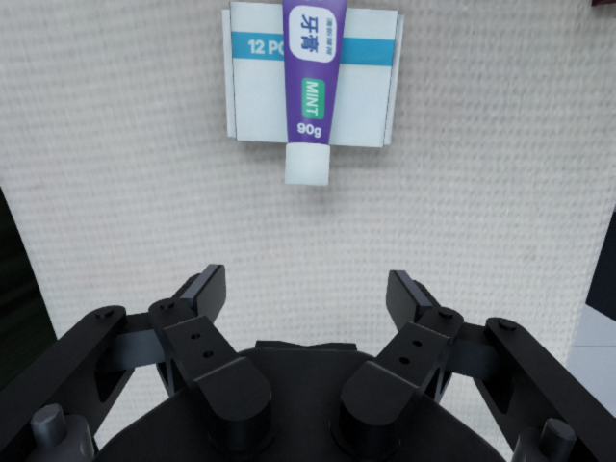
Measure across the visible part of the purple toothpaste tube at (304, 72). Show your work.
Real size ≈ 3.8 cm
Endpoints: (284, 72), (338, 72)
Size in the image = 338 - 284 = 54 px
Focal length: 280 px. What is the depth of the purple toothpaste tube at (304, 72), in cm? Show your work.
Distance from the camera = focal length × real size / size in the image = 280 × 3.8 / 54 = 19.7 cm
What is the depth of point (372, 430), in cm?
5.2
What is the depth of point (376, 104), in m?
0.22
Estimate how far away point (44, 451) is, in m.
0.06
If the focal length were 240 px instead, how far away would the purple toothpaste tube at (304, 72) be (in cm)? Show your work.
Distance from the camera = focal length × real size / size in the image = 240 × 3.8 / 54 = 16.9 cm
